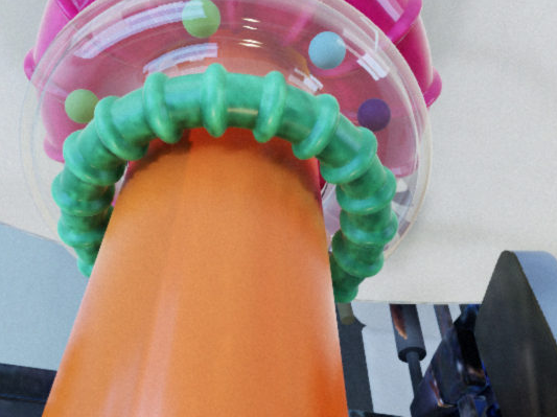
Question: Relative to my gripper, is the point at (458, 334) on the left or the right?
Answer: Right

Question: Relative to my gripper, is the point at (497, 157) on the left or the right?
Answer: Right

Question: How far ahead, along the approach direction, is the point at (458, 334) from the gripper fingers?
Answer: About 16.1 centimeters

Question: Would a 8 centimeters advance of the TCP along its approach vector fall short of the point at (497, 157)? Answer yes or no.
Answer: Yes

